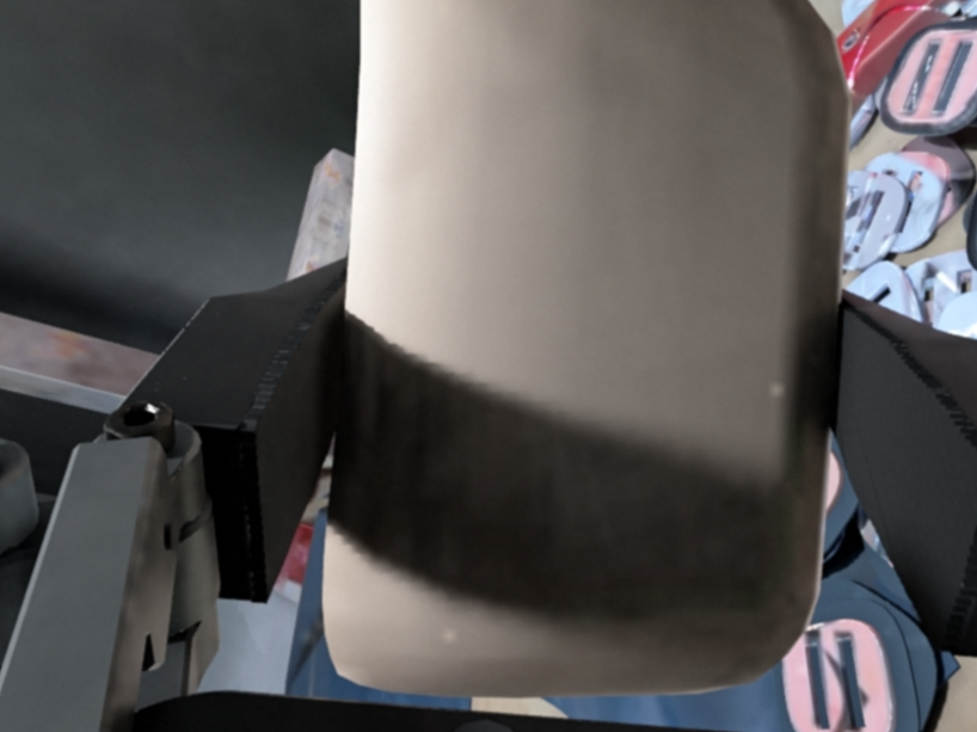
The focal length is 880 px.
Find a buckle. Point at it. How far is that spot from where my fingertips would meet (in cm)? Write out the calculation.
Where the fingertips would meet: at (583, 276), depth ~ 13.8 cm
Buckle: at (945, 62), depth ~ 32.1 cm
Forward = object depth - fingertip depth = 32.1 - 13.8 = 18.3 cm
Right of the fingertips ~ 15.2 cm
Down from the fingertips ~ -7.2 cm
Distance = sqrt(forward**2 + right**2 + down**2) = sqrt(18.3**2 + 15.2**2 + (-7.2)**2) = 24.9 cm
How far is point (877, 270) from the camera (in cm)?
34.4
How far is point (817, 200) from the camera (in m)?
0.111
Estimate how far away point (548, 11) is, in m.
0.098
